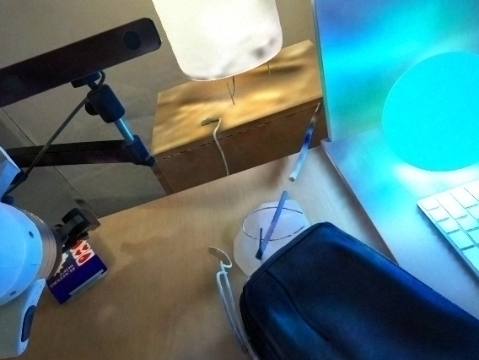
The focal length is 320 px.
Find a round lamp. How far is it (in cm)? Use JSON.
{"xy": [454, 90], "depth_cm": 33.8}
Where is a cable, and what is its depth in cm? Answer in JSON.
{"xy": [244, 351], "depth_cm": 30.5}
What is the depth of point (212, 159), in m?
0.840
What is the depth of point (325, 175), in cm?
50.7
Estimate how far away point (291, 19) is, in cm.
121.3
